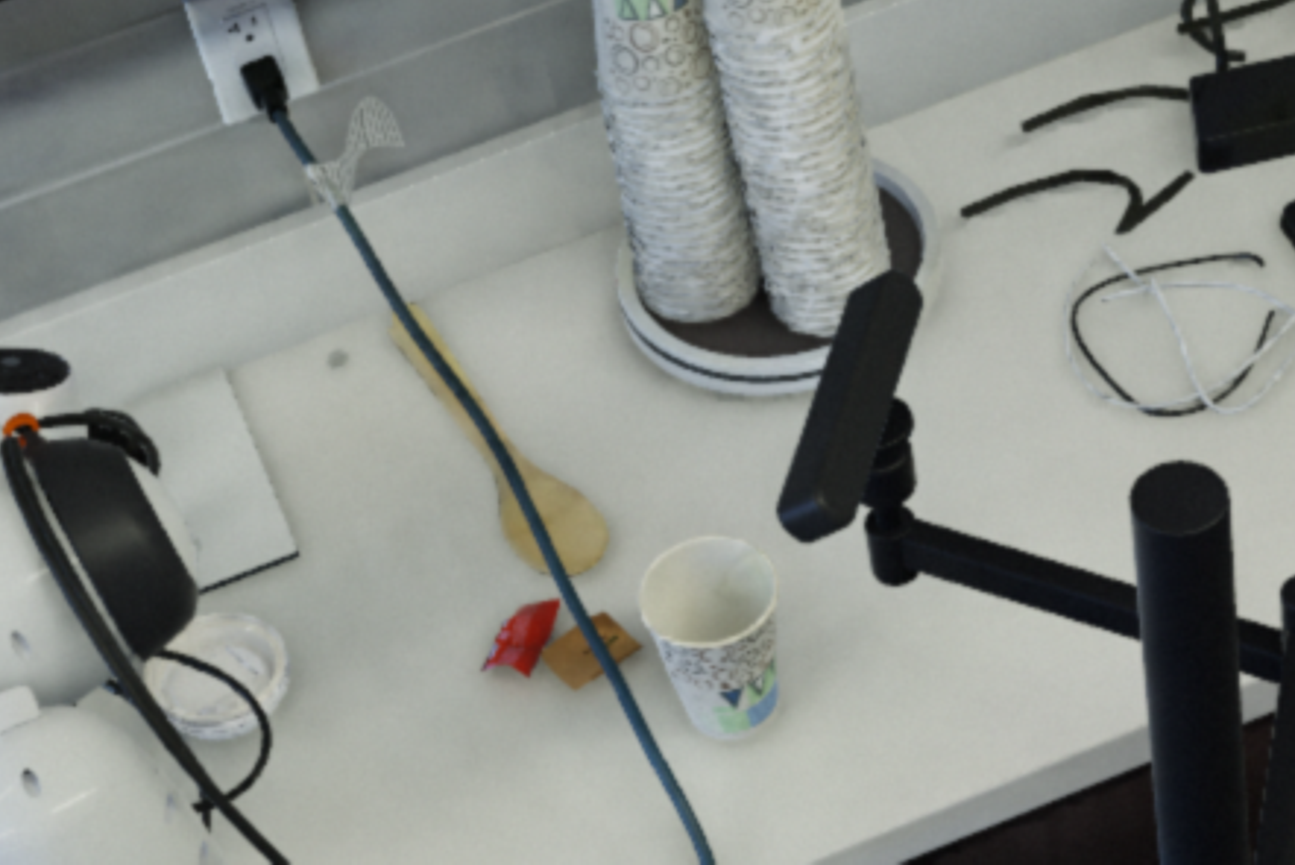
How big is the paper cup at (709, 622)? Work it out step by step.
Real size ≈ 12.8 cm
Endpoints: (709, 536), (709, 735)
Apparent size = 735 - 536 = 199 px
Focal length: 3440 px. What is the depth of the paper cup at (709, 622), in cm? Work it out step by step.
Distance from the camera = focal length * real size / apparent size = 3440 * 12.8 / 199 = 221.3 cm
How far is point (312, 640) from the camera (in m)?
2.287
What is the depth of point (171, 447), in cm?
243.0
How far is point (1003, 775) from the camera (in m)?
2.116
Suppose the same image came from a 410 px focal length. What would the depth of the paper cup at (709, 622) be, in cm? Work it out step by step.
Distance from the camera = focal length * real size / apparent size = 410 * 12.8 / 199 = 26.4 cm
